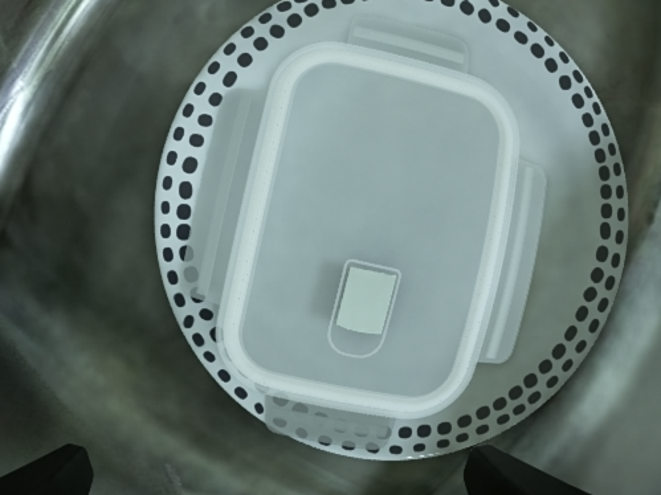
(1) If I'm the end effector, what's the offset to the white patterned plate at column 560, row 142 from my fingertips, in cm? Just the number. Use signs: + is left and down and forward.
Solution: -15.6, -8.5, 11.2
(2) camera image wise should i go up or down to be aiming at the spot at column 235, row 487
Solution: down
(3) Which way must you shift to be aligned with the translucent lid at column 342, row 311: left or right?
Solution: right
(4) distance gripper fingertips→the spot at column 129, row 111, in cm? Just the number.
Solution: 20.9
(5) With 20 cm more along my pointing direction, would I still be short of the translucent lid? Yes or no?
Solution: No.
(6) Going 7 cm along the direction the fingers point: short of the spot at column 235, row 487 still? Yes or no?
Solution: Yes.
